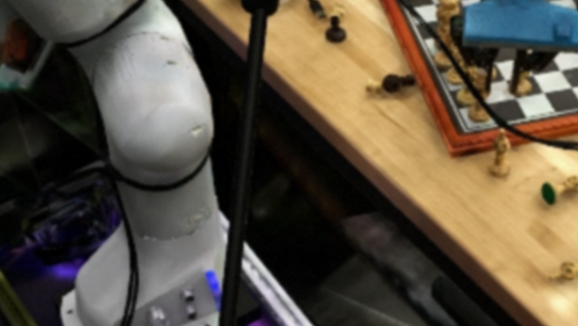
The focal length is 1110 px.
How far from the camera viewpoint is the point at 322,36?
1.609m

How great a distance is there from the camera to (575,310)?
3.944ft

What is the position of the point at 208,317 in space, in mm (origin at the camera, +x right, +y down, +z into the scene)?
(-96, 187, 1356)

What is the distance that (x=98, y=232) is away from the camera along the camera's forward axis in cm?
147.3

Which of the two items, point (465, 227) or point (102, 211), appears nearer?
point (465, 227)

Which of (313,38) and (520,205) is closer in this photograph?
(520,205)

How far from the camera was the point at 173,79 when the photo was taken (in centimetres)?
109.9

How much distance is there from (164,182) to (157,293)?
0.165 metres

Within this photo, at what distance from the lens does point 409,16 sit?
159.6 cm

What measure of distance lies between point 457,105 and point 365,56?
0.610 feet

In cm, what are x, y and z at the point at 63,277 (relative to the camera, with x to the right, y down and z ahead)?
(-29.2, 14.8, 146.9)

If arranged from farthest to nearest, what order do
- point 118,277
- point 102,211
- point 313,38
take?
1. point 313,38
2. point 102,211
3. point 118,277

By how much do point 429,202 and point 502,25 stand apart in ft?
1.001

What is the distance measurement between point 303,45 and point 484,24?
1.709 feet

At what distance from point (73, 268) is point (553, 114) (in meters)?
0.659

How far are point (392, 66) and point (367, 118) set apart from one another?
0.380 feet

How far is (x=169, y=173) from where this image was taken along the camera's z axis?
1167mm

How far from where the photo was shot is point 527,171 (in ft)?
4.490

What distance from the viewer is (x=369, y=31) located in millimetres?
1611

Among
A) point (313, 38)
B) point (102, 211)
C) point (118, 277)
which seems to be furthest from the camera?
point (313, 38)

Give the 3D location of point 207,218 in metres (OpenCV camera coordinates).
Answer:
(-0.094, 0.063, 1.290)

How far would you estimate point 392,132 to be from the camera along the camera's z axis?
1443mm
